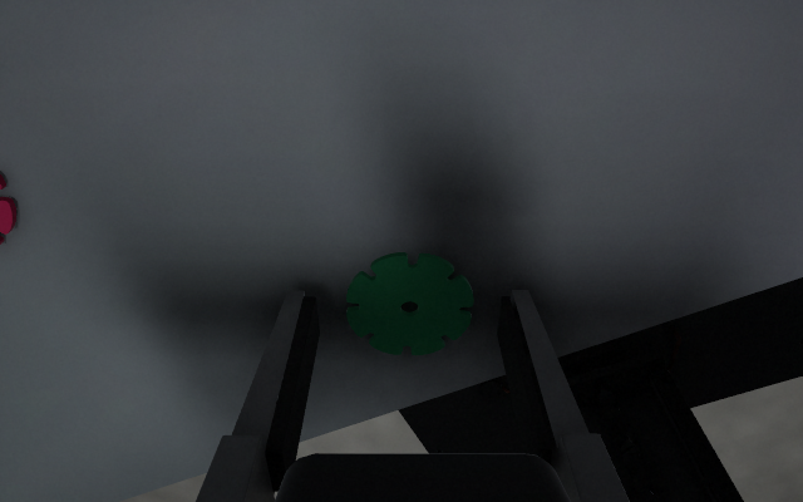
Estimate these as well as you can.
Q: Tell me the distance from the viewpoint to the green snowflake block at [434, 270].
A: 13.3 centimetres
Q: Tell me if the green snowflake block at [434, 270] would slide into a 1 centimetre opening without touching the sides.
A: no
